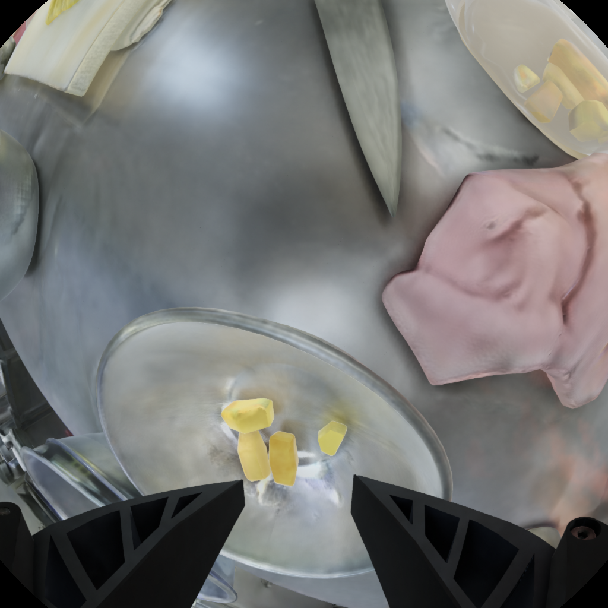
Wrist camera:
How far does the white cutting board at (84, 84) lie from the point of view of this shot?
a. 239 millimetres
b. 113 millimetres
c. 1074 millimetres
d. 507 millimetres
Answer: b
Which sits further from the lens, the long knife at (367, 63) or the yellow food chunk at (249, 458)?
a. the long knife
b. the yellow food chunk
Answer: b
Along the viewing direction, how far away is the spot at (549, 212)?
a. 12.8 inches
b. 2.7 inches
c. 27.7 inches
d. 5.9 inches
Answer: b
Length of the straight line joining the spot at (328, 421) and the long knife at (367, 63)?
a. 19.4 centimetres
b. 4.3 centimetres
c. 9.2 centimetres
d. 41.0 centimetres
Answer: a
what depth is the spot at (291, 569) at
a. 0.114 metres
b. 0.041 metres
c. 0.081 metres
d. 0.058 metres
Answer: a
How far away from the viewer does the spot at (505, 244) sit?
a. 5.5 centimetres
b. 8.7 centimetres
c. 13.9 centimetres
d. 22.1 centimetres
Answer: b
